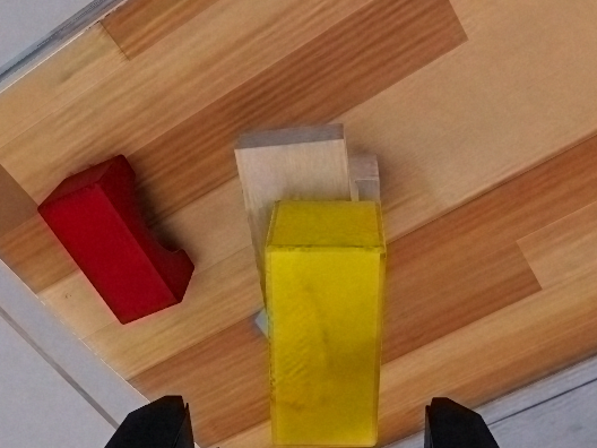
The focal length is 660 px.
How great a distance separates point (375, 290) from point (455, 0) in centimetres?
13.9

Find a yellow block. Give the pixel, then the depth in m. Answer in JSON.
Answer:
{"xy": [317, 283], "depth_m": 0.156}

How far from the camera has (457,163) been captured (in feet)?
0.90

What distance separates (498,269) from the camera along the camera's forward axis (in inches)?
11.63

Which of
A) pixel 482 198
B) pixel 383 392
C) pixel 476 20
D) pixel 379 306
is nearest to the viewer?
pixel 379 306

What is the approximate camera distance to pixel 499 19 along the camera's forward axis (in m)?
0.25

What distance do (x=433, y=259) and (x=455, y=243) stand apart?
0.040ft

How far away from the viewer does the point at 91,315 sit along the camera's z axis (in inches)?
12.65

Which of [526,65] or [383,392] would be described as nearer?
[526,65]

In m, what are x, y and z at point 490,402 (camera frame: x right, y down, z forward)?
(0.099, 0.092, 0.331)

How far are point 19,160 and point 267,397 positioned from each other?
0.16 metres

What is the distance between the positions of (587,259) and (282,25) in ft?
0.55

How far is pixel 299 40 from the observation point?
256 mm

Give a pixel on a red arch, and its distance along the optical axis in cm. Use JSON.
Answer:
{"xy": [111, 222], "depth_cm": 26.2}

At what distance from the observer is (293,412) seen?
17.2cm

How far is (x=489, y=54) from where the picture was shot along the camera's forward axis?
0.829 ft

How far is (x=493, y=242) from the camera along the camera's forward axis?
0.949ft

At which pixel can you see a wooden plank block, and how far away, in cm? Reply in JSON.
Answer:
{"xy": [277, 160], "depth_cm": 17.5}

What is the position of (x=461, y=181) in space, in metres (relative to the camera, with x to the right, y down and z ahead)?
(0.070, -0.018, 0.277)

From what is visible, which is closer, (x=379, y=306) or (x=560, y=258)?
(x=379, y=306)
